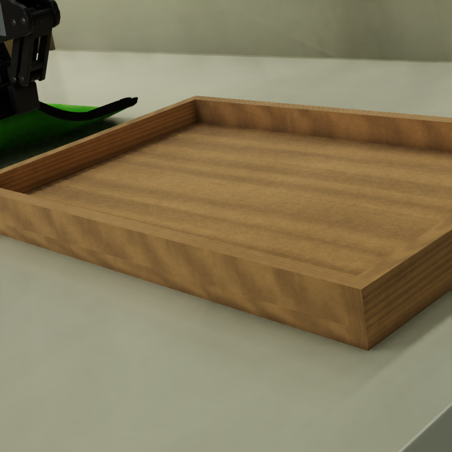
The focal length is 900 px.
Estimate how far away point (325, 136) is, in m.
0.55
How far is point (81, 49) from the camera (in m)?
1.06
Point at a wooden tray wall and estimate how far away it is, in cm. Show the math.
Position in the image: (199, 257)
Edge pixels: (177, 275), (187, 234)
Apparent size = √((187 − 177)² + (275 − 234)²) = 42 px
Physical size ≈ 1.9 cm
Depth = focal length × physical size / apparent size = 900 × 1.9 / 42 = 40.7 cm
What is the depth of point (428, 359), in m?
0.32
